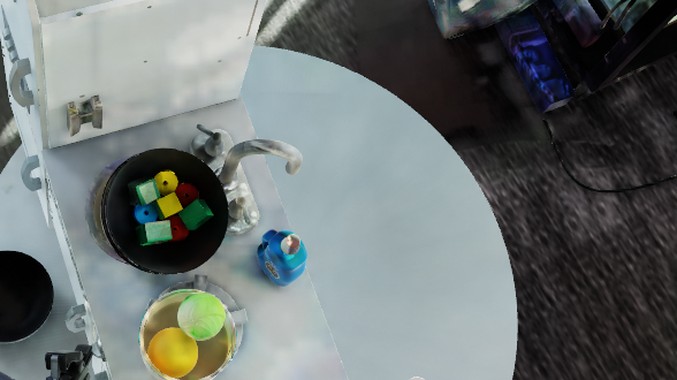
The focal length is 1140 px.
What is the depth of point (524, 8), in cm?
310.5
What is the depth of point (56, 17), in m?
1.278
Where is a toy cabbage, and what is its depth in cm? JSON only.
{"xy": [205, 321], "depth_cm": 144.1}
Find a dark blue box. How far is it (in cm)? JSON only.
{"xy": [530, 58], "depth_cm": 311.6}
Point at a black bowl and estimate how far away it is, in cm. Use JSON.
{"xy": [120, 226], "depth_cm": 154.6}
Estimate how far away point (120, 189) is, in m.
1.550
